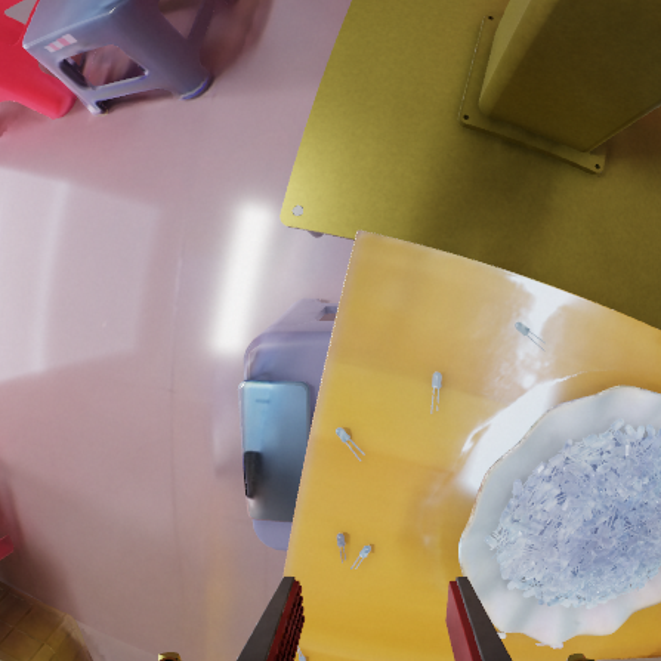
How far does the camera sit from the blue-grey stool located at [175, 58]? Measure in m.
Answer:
0.630 metres.
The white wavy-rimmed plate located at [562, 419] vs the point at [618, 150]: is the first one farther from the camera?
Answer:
Nope.
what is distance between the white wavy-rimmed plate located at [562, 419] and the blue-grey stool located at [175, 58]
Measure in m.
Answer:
0.814 metres.
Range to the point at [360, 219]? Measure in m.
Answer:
0.447 metres.
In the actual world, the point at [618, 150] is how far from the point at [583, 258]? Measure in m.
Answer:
0.158 metres.
